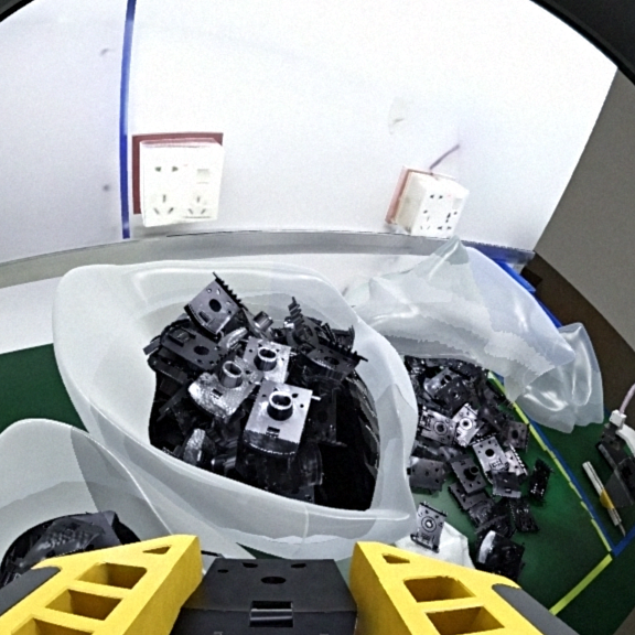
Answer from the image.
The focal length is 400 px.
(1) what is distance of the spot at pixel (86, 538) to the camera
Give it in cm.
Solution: Roughly 17.2 cm.
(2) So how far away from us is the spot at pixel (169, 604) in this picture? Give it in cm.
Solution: The depth is 5.5 cm.
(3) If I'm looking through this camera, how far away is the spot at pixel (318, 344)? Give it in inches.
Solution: It's roughly 14.1 in from the lens.
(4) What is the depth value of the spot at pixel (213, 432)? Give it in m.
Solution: It's about 0.275 m away.
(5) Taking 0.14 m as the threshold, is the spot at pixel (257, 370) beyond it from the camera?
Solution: Yes.
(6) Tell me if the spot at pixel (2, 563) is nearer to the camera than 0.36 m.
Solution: Yes.
